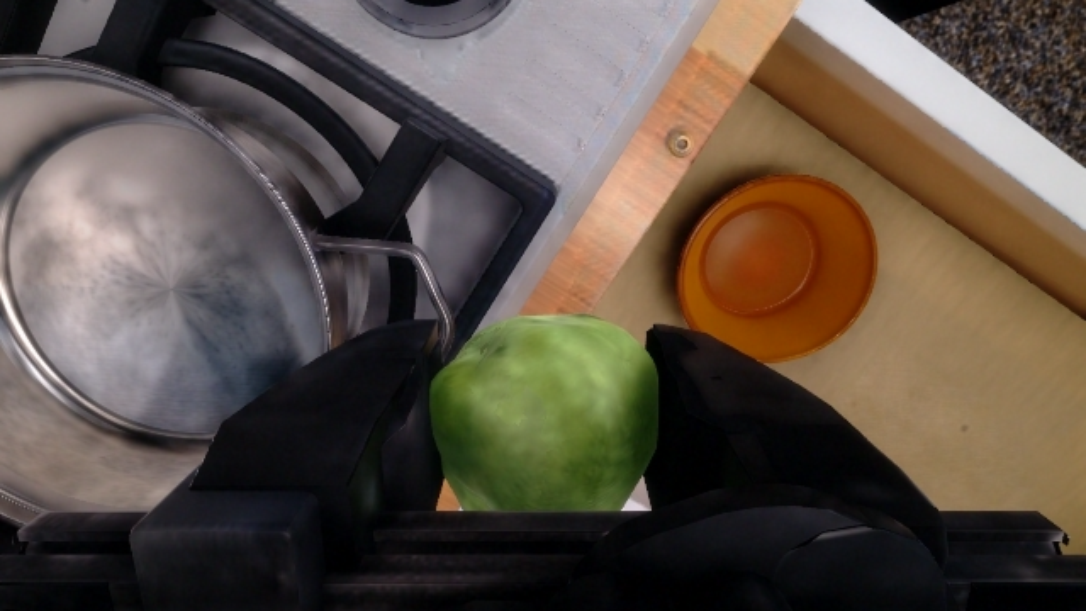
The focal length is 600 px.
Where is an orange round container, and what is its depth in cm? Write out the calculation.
Location: (755, 258)
Edge pixels: (695, 224), (865, 305)
Size in pixels = sqrt((865 - 695)^2 + (305 - 224)^2) = 188 px
Real size: about 8.0 cm
Depth = focal length * real size / size in pixels = 600 * 8.0 / 188 = 25.5 cm
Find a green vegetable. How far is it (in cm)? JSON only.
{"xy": [591, 401], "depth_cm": 7.1}
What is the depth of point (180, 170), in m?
0.138
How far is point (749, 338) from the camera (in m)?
0.262
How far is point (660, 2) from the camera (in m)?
0.146
